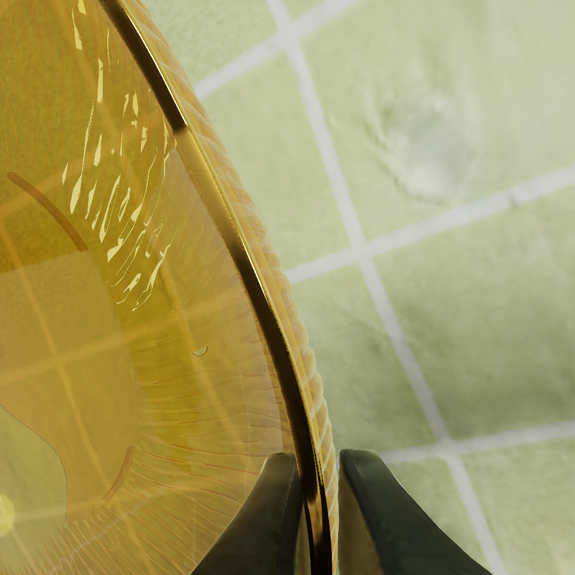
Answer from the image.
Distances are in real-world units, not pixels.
range pixel (238,151) to pixel (540,258):
58 mm
pixel (537,96) distance from viewpoint:
99 mm
range to pixel (473,451):
122 mm
